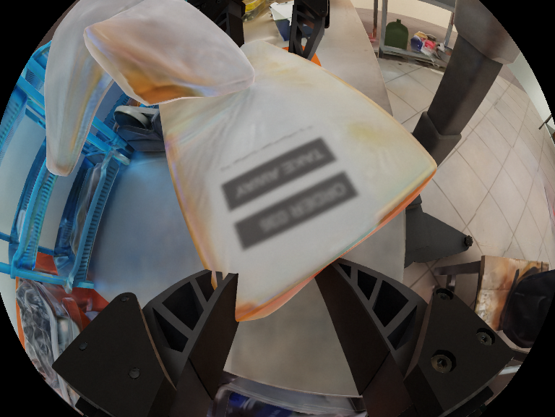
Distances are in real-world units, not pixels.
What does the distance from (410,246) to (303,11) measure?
1065mm

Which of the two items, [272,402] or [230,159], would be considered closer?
[230,159]

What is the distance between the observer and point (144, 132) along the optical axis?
0.277 meters

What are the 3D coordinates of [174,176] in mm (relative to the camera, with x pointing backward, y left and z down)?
(-90, 51, -16)

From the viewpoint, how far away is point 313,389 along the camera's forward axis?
0.518 ft

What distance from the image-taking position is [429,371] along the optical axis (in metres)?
0.019

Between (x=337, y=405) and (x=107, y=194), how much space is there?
97.6 cm

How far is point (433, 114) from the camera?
1.387 ft

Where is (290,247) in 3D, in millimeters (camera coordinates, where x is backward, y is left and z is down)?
(-73, -5, 15)

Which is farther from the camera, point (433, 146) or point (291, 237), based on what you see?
point (433, 146)

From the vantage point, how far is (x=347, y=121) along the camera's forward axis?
0.084m

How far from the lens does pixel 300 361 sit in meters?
0.174

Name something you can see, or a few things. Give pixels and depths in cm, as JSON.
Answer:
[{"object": "white takeaway package", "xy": [280, 177], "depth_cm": 8.1}, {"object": "blue plastic basket rack", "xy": [69, 279], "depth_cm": 20.4}]

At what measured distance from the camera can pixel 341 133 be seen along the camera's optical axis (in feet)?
0.268

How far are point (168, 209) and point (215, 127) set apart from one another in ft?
0.759

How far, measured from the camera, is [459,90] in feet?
0.916

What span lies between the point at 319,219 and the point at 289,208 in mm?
12

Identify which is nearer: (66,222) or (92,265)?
(92,265)
